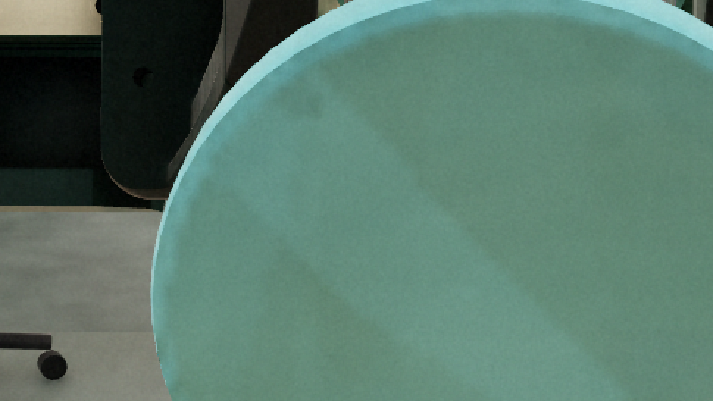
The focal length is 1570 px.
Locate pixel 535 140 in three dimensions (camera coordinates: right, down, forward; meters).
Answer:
(0.011, -0.004, 0.094)

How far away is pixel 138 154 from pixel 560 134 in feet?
0.491

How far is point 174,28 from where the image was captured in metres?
0.238

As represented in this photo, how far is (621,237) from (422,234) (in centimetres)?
1.2

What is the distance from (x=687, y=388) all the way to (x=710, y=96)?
0.80 inches

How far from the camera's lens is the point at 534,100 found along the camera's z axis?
93mm

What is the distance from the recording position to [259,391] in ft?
0.340

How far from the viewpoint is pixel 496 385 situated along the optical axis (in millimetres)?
102

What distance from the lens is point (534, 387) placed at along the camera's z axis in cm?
10.2

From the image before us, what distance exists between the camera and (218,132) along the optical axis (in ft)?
0.316

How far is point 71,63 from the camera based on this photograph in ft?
0.868

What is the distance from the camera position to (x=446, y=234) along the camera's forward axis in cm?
9.8

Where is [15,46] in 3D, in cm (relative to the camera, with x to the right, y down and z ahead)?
(-5.5, -2.5, 25.8)

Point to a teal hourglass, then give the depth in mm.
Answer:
(493, 193), 96 mm

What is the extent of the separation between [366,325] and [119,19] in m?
0.146
